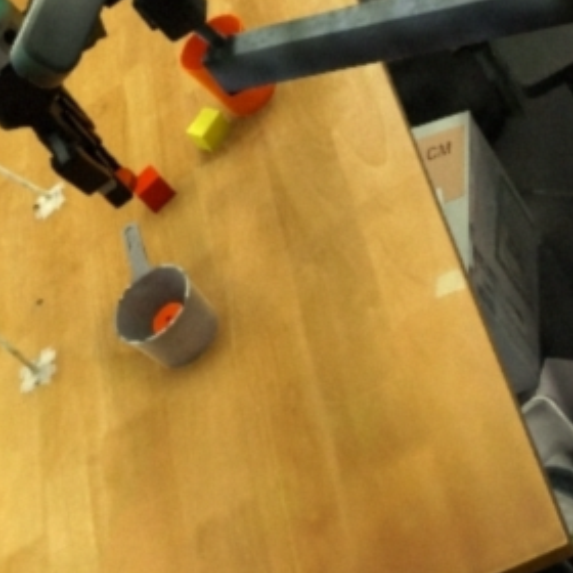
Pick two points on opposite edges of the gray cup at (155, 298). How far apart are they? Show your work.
Real span ≈ 8.6 cm
Opposite edges: (118, 336), (183, 271)
Span in the image = √((183 - 118)² + (336 - 271)²) = 92 px
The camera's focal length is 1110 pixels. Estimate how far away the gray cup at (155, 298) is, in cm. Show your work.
Distance = focal length · real span / span in the image = 1110 · 8.6 / 92 = 103.8 cm
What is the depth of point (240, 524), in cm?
92.3
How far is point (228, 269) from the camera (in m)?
1.09
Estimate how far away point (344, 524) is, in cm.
86.6
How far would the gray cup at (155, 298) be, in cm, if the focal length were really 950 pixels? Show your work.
Distance = focal length · real span / span in the image = 950 · 8.6 / 92 = 88.8 cm
